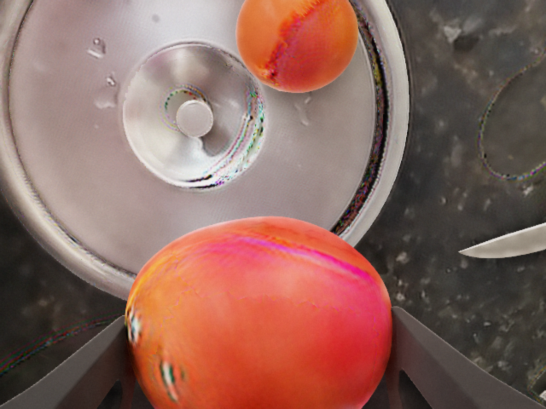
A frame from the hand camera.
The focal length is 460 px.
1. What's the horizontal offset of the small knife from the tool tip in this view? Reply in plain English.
It's 133 millimetres to the right.
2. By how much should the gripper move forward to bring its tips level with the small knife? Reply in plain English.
About 123 millimetres, forward only.
